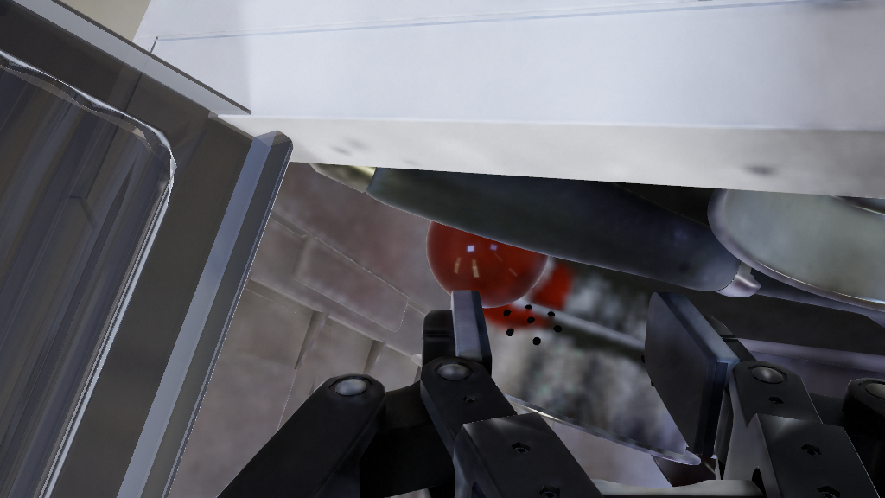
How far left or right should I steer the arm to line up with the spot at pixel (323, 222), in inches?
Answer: 2.5 left
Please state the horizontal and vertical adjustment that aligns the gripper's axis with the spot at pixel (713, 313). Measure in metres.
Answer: 0.088 right, then 0.043 down
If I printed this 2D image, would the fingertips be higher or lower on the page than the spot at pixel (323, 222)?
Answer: Lower.
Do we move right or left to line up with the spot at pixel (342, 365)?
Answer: left
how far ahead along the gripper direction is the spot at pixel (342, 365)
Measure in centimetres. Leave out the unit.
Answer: 5.1
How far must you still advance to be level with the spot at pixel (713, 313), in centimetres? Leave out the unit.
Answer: 10.1
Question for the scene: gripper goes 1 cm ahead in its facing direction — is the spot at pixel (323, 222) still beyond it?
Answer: Yes.
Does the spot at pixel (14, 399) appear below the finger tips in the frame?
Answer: Yes.
